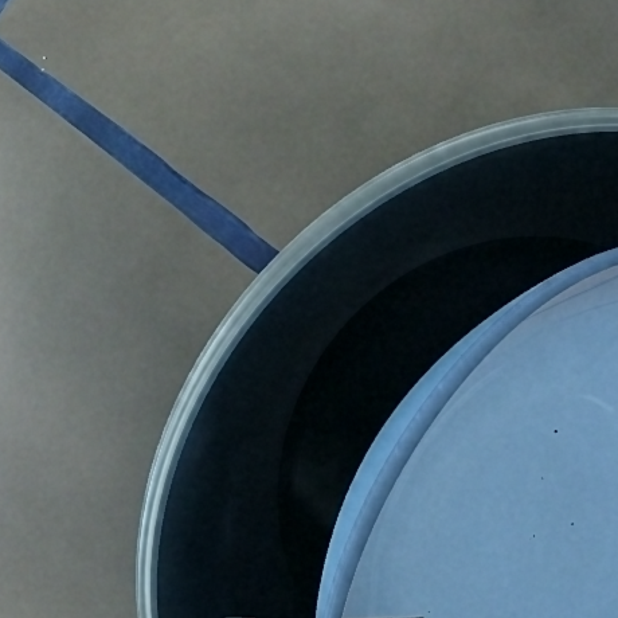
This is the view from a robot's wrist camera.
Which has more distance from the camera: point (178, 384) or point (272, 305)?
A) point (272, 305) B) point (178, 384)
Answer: B)
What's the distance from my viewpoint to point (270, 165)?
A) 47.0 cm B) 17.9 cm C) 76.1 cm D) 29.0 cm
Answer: B)
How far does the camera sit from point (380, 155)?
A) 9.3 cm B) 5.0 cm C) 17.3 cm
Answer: C)
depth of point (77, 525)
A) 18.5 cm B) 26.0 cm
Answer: A)
